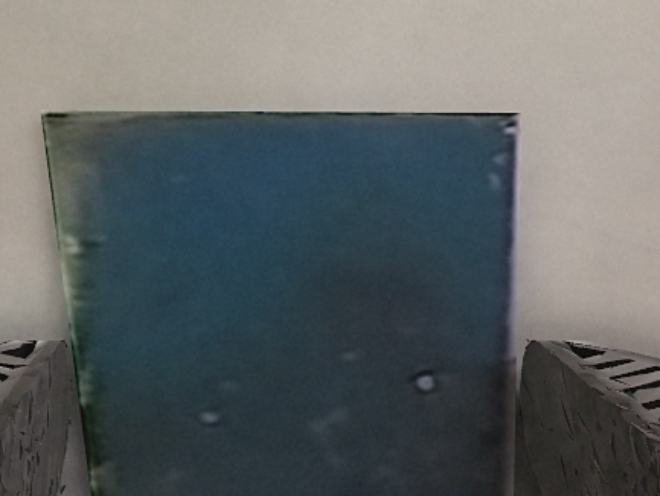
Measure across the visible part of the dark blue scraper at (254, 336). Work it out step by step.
Actual span ≈ 4.7 cm
Opposite edges: (70, 336), (516, 336)
Apparent span = 516 - 70 = 446 px
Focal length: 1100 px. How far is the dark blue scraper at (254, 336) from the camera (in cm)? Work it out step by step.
Distance = focal length · actual span / apparent span = 1100 · 4.7 / 446 = 11.6 cm
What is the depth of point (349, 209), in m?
0.124
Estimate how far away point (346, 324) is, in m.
0.117
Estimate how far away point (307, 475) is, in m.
0.108
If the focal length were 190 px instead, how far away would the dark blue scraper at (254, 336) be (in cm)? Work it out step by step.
Distance = focal length · actual span / apparent span = 190 · 4.7 / 446 = 2.0 cm
